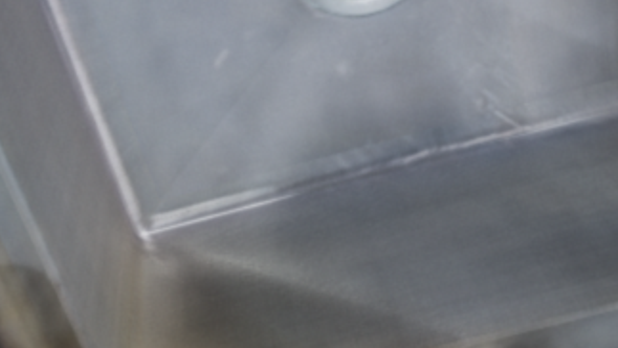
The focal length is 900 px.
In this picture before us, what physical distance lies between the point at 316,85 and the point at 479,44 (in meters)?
0.134

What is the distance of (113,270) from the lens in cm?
66.1

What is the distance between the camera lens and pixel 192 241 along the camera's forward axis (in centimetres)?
75.2

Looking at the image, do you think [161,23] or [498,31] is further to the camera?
[498,31]

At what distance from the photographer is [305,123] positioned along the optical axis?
0.748 m

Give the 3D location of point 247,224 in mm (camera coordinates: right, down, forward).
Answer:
(-52, 43, 756)

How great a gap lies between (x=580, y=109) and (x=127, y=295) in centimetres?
40.5

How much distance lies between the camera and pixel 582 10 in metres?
0.737

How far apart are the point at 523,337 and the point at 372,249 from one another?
0.138m

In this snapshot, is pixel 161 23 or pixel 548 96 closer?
pixel 161 23

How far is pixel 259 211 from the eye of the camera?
769 mm

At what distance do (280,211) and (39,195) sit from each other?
0.275m

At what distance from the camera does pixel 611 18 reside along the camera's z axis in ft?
2.437

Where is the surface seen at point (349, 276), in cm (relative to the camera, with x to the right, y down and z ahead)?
(2.9, 7.6, 67.5)

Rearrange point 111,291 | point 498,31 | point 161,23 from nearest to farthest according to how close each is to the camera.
point 111,291 → point 161,23 → point 498,31

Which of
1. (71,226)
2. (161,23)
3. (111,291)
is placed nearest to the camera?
(71,226)

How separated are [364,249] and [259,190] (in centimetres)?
11.9

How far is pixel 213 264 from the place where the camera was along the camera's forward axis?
2.362ft

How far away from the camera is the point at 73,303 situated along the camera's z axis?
1.774ft

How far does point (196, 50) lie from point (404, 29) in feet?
0.546

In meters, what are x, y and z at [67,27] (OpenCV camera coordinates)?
(-0.182, -0.111, 0.670)

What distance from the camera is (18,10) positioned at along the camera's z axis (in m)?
0.580
